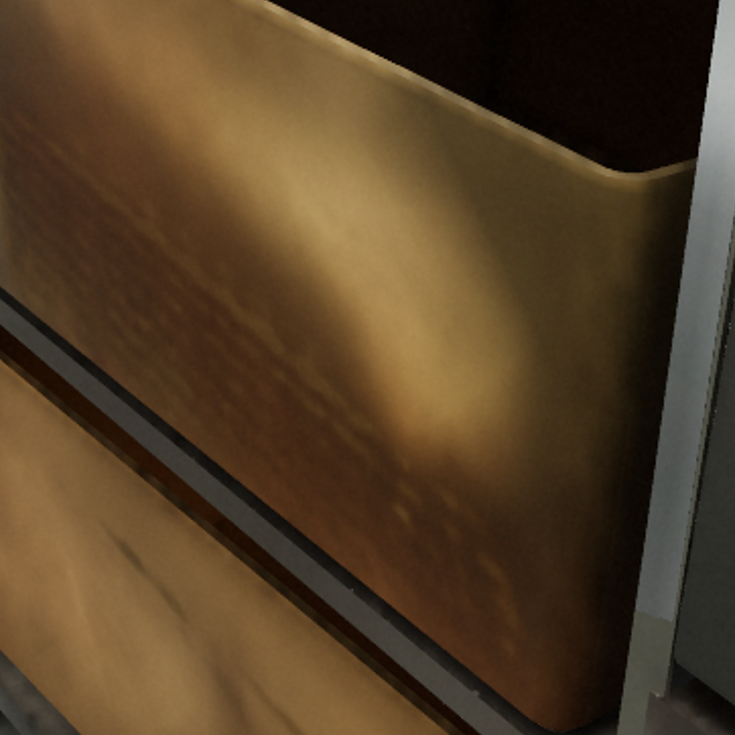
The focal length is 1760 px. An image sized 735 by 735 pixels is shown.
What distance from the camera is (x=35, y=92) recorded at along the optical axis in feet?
1.522

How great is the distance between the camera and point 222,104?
0.391 meters

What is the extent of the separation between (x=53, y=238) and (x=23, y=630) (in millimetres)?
170

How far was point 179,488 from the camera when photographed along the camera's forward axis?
66.7cm

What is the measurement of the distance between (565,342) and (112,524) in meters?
0.231

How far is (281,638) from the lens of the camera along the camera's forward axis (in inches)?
17.84

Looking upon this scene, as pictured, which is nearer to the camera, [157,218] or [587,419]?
[587,419]

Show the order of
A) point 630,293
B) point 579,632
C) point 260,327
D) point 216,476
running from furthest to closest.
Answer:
point 216,476 → point 260,327 → point 579,632 → point 630,293

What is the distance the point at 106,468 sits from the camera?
0.507 m

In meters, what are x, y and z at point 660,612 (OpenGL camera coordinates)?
(0.053, -0.044, -0.317)

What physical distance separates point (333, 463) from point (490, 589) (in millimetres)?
54

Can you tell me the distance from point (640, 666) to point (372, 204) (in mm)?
106

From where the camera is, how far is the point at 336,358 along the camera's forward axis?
381mm

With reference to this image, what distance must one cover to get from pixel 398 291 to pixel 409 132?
0.034m

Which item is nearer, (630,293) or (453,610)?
(630,293)

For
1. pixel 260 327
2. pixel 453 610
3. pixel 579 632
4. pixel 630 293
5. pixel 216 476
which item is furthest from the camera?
pixel 216 476

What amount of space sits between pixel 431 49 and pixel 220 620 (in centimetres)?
25.7

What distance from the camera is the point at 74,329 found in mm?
485

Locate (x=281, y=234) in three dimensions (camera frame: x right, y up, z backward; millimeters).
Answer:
(-19, 29, -386)

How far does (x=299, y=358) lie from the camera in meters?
0.394

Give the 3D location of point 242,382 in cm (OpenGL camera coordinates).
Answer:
(-2.9, -0.4, -41.7)

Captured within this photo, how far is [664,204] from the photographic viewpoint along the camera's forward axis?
0.302 m

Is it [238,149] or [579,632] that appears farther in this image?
[238,149]
